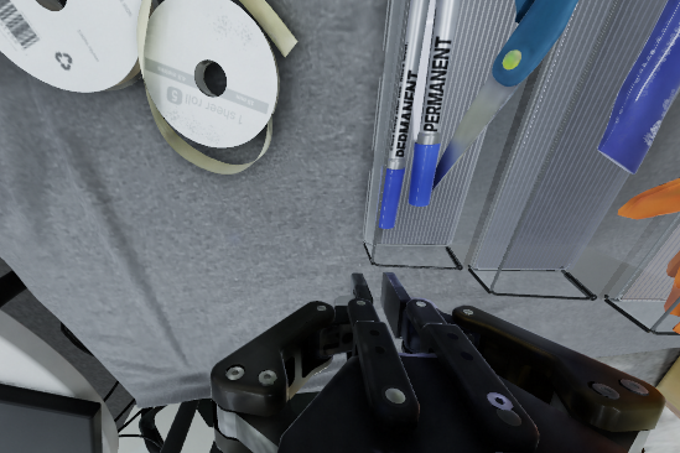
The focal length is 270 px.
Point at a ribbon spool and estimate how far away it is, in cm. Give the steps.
Pixel: (172, 36)
Opposite edges: (146, 82), (279, 82)
Apparent size = 279 - 146 = 133 px
True size ~ 8.3 cm
Distance = focal length * true size / apparent size = 270 * 8.3 / 133 = 16.8 cm
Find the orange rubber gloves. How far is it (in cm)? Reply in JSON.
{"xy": [647, 202], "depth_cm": 14.3}
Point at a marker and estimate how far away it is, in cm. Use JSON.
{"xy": [448, 0], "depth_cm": 14.6}
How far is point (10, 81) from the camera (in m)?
0.183
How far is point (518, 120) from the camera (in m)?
0.195
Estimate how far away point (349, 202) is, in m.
0.229
